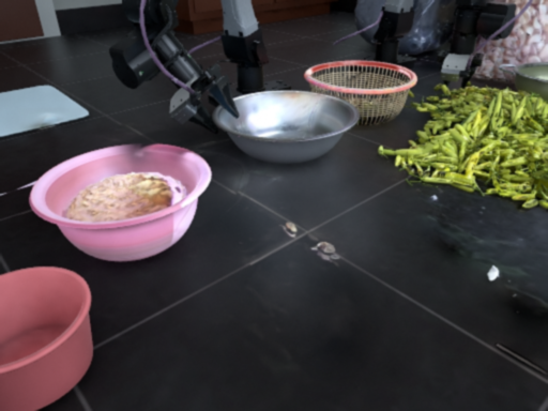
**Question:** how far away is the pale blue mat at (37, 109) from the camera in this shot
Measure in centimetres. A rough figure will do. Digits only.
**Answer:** 108

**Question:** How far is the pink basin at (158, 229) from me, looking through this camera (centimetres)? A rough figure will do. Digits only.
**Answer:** 53

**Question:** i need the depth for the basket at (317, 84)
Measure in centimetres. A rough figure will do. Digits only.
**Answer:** 92

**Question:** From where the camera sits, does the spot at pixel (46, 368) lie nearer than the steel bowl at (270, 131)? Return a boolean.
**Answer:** true

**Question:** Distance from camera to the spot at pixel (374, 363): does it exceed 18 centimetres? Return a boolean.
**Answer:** true

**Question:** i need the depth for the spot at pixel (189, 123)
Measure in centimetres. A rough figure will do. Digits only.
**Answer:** 100

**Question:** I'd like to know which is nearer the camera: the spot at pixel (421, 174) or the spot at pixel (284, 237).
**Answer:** spot at pixel (284, 237)

